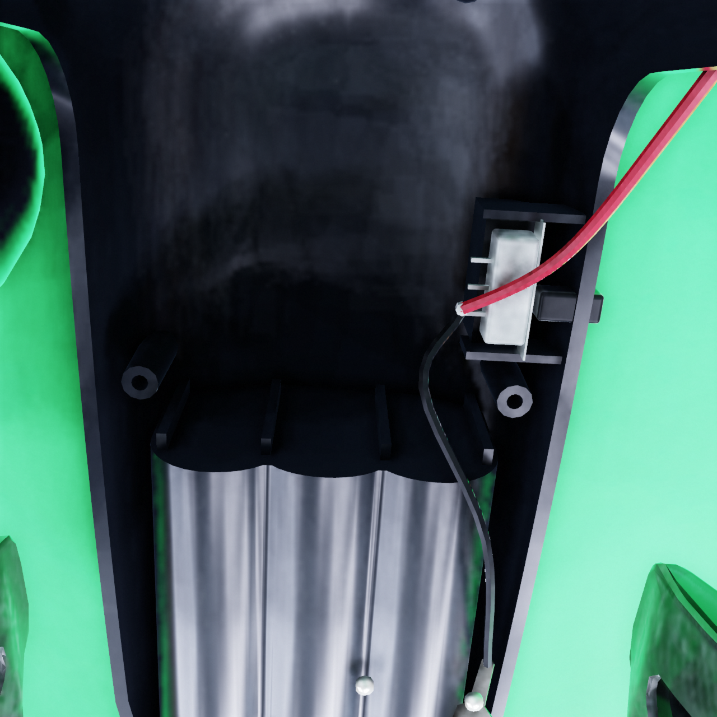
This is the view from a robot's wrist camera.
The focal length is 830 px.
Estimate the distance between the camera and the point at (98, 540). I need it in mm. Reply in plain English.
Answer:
In camera coordinates, the point at (98, 540) has a depth of 106 mm.
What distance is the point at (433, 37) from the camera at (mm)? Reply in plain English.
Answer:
The distance between the lens and the point at (433, 37) is 101 mm.
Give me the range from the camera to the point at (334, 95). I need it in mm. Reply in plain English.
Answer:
The point at (334, 95) is at a depth of 104 mm.
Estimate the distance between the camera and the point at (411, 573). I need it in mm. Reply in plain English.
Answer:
From the lens, the point at (411, 573) is about 102 mm away.
